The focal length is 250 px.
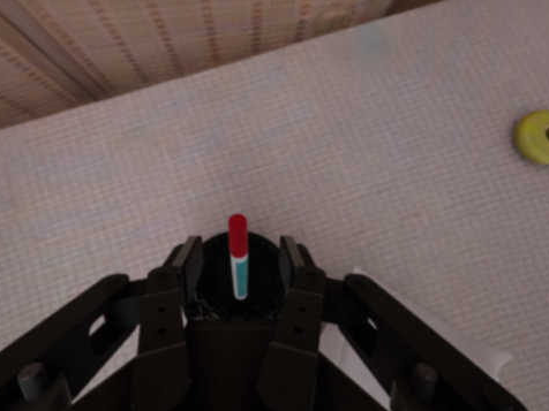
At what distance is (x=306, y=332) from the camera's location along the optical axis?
7.0 cm

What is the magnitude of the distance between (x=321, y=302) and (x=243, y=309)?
0.701ft

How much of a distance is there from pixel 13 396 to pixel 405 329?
10.9 cm

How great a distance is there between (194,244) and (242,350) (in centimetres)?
7.3

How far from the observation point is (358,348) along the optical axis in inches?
3.82

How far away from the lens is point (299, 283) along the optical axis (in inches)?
3.92

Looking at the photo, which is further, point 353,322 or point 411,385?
point 353,322

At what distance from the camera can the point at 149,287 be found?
0.091 meters

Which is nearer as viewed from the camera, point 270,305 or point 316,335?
point 316,335

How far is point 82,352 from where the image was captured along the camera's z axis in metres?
0.074

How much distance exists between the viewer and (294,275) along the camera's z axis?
0.373 ft

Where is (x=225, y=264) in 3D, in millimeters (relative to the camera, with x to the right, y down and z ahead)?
(-59, 72, 276)

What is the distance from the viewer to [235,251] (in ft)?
0.596

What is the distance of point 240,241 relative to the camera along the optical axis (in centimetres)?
17.1

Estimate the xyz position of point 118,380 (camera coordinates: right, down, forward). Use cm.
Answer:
(-4.0, 4.5, 5.7)

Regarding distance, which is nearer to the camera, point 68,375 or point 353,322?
point 68,375

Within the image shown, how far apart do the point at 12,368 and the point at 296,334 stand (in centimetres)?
7.5
